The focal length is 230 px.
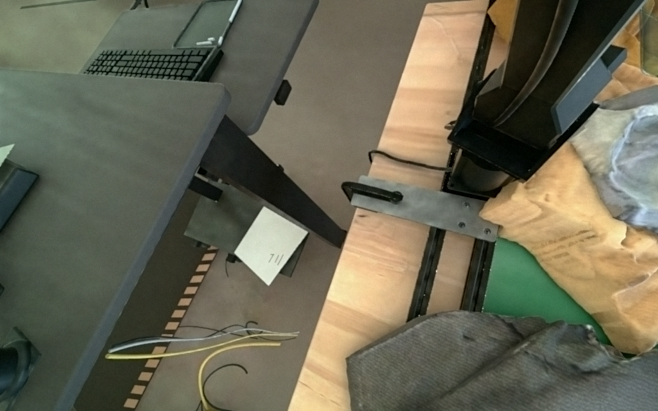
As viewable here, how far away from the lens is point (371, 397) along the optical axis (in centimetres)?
25.5

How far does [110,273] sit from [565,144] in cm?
54.6

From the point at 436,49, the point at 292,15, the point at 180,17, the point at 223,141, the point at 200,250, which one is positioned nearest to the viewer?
the point at 223,141

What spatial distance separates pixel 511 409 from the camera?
20.1 cm

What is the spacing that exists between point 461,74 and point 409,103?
0.316 ft

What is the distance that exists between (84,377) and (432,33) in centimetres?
72.5

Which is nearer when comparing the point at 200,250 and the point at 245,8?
the point at 245,8

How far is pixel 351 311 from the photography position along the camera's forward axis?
1.084 ft

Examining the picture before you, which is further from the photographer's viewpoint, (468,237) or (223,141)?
(223,141)

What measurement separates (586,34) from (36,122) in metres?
0.792

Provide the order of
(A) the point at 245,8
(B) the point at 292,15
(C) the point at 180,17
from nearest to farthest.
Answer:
(B) the point at 292,15, (A) the point at 245,8, (C) the point at 180,17

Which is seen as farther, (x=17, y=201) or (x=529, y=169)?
(x=17, y=201)

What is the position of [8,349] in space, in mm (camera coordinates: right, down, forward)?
(-362, 163, 262)

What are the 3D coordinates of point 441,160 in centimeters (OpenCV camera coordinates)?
(17.6, -7.1, 36.2)

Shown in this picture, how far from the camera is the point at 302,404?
31.1 cm

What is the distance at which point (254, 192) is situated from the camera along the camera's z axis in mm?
461

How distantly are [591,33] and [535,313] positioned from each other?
11.56 inches

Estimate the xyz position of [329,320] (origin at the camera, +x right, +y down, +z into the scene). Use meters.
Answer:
(0.001, 0.166, 0.335)

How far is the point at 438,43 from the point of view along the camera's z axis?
434 millimetres

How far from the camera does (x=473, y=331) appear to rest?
24.3 cm

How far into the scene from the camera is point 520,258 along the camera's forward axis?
290 mm

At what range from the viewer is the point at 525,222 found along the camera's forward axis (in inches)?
10.56

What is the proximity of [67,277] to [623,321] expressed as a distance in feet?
2.060
